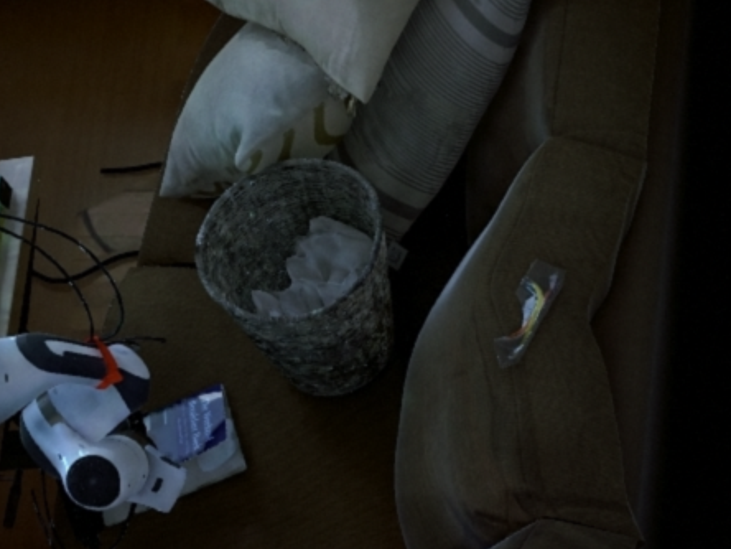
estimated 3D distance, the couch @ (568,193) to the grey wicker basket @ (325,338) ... 0.5 m
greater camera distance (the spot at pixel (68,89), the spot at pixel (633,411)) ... the spot at pixel (68,89)
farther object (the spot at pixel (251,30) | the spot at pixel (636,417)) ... the spot at pixel (251,30)
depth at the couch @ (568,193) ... 2.2 m
